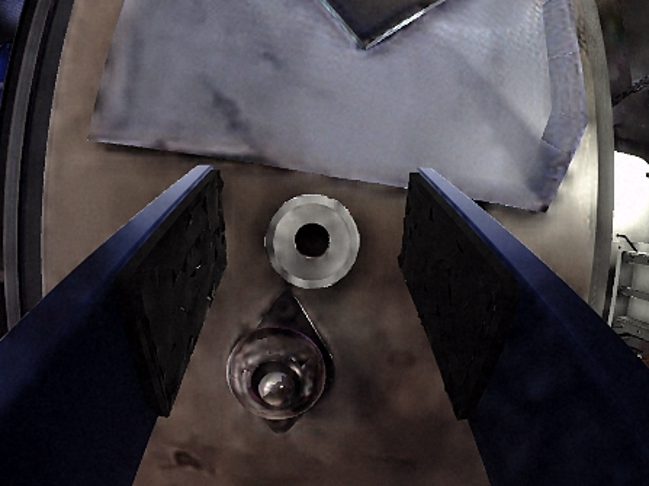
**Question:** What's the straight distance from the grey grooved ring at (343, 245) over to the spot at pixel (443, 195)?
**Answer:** ~1.5 inches.

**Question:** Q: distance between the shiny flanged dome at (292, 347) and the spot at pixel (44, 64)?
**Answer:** ~6.2 inches.

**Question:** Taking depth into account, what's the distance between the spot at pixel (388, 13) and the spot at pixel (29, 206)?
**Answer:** ~6.3 inches.

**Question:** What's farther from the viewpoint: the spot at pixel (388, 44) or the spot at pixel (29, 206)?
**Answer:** The spot at pixel (29, 206).

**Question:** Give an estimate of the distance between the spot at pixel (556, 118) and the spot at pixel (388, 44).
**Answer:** ~2.5 inches.

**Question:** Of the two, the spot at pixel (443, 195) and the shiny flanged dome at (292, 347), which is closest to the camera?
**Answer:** The spot at pixel (443, 195).

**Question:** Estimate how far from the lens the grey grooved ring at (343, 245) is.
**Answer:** ~4.0 inches.

